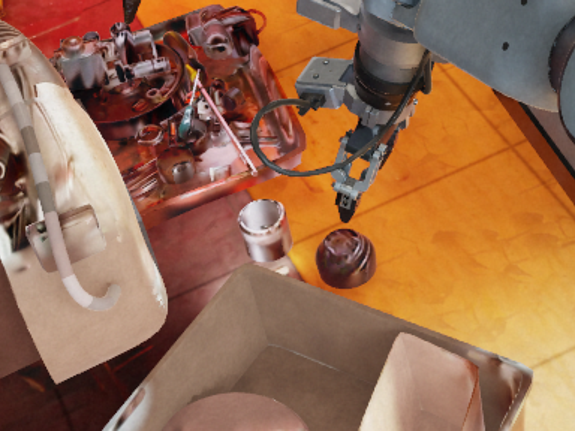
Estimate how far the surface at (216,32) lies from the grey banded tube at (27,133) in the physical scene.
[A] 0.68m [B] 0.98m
A
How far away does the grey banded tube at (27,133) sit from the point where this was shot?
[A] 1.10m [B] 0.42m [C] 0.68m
A
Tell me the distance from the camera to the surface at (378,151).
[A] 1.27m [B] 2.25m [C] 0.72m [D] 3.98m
A
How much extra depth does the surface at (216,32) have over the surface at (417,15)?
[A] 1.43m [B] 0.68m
B
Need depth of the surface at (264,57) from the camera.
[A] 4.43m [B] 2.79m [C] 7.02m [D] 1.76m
D
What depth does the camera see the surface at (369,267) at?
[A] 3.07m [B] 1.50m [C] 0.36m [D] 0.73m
B
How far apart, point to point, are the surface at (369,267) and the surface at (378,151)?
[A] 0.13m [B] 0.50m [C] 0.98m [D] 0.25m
D
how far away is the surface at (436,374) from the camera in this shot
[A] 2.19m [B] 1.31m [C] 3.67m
B
